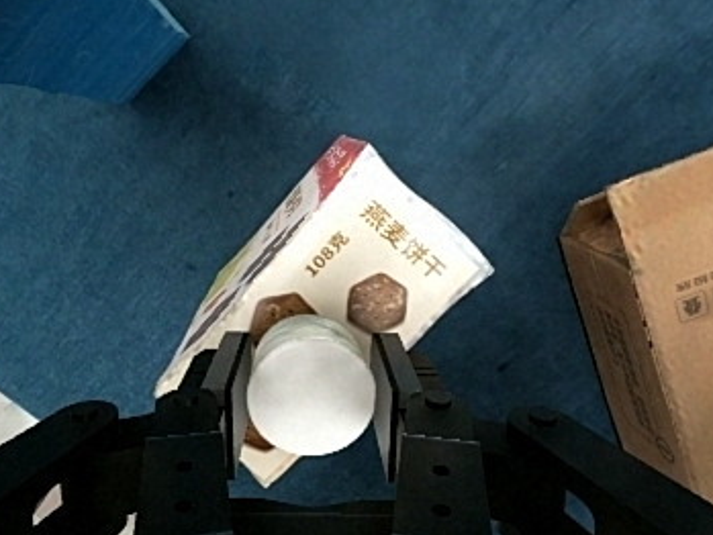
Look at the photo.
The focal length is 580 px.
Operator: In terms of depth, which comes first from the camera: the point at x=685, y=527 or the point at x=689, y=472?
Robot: point at x=685, y=527
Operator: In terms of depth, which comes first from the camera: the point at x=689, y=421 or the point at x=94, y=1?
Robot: point at x=94, y=1
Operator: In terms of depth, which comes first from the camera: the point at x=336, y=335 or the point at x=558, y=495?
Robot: point at x=558, y=495
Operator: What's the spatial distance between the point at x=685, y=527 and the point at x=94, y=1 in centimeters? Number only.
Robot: 18.3
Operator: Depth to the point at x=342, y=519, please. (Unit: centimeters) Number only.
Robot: 8.2
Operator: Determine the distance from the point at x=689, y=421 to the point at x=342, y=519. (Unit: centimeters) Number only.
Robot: 24.5
